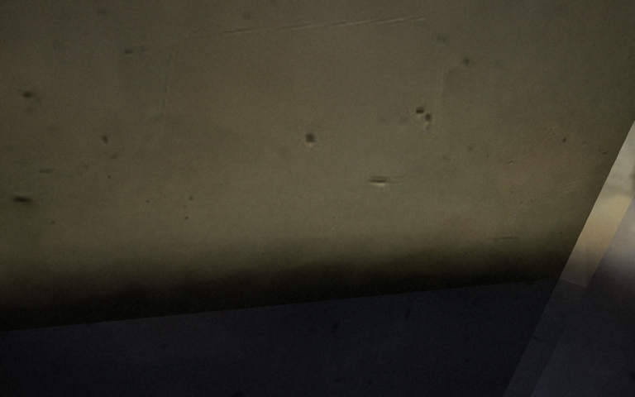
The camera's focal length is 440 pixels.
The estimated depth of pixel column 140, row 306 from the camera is 0.378m.
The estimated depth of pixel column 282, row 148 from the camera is 0.346m.
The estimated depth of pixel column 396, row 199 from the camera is 0.403m.
